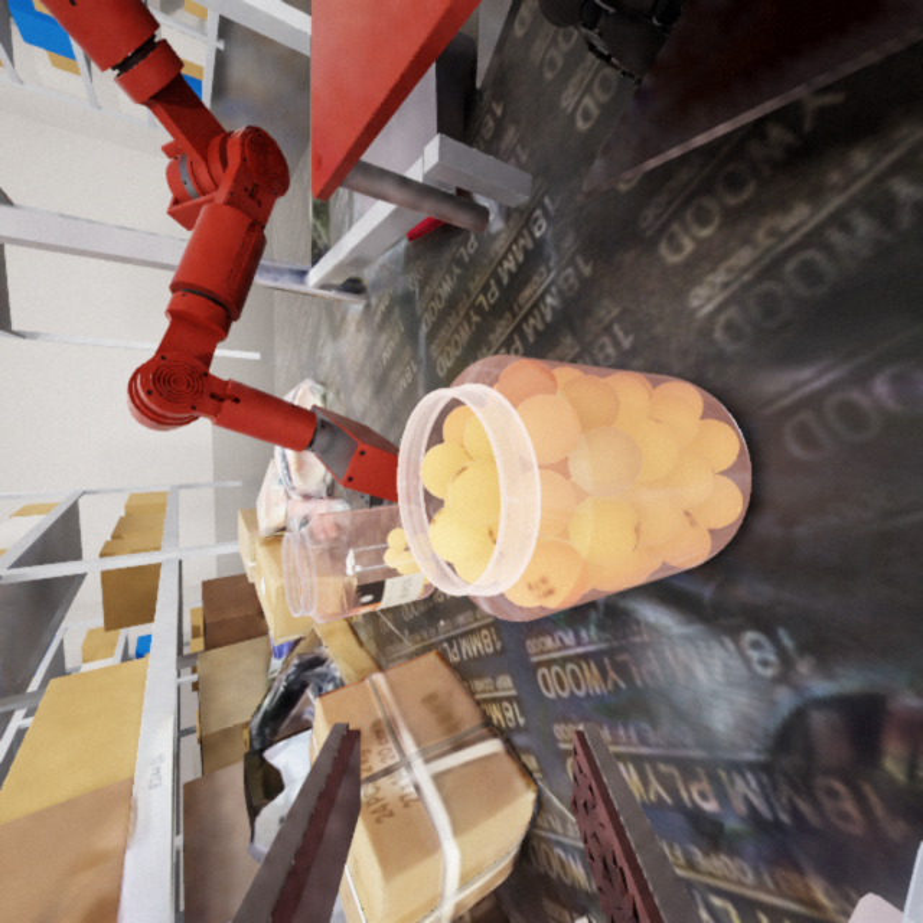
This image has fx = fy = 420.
What is the lateral distance, with direction, from the gripper tips to the spot at pixel (778, 367)? In centimetres, please. Use signs: + is left.
-21.6

What is the vertical displacement of the spot at pixel (778, 367) from the gripper axis in the tool frame? In centimetres, please. Positive means up.
+12.8

In gripper coordinates, how is the spot at pixel (757, 3) offset from the fingertips? In centimetres, please. Use signs: + is left and up and forward.
[-12.9, +26.8, +9.9]

From the tips of the fingers, how far is it to the spot at pixel (879, 449)? In centimetres, please.
29.9

